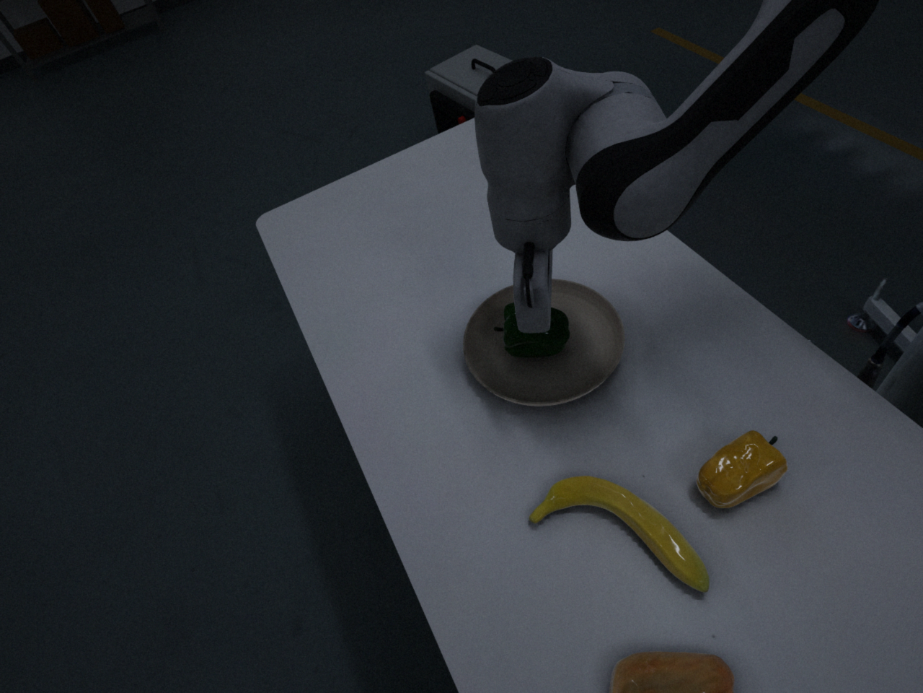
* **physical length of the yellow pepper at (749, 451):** 9 centimeters
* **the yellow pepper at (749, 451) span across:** 7 centimeters
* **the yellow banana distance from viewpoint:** 59 centimeters
